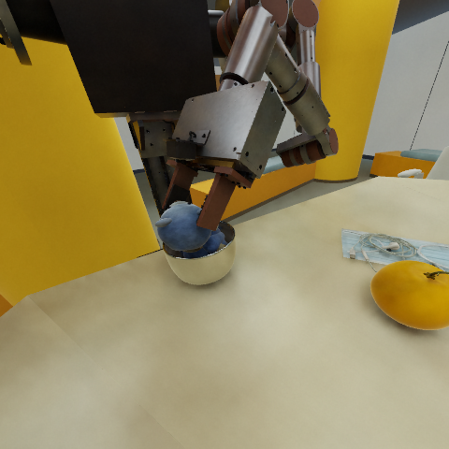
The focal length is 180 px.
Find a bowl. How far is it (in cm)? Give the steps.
Position in the image: (203, 274)
Edges: (172, 268), (235, 244)
Size in the image = √((235 − 172)² + (268 − 244)²) = 67 px
True size ≈ 9.5 cm
Depth = focal length × true size / size in the image = 180 × 9.5 / 67 = 25.5 cm
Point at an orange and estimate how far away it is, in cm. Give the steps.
Position in the image: (416, 288)
Edges: (407, 326), (428, 263)
Size in the image = √((428 − 407)² + (326 − 263)²) = 66 px
True size ≈ 7.2 cm
Depth = focal length × true size / size in the image = 180 × 7.2 / 66 = 19.6 cm
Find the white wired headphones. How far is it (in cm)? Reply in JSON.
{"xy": [397, 246], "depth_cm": 30.9}
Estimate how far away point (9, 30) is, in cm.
29.7
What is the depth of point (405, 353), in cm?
18.5
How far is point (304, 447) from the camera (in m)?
0.136
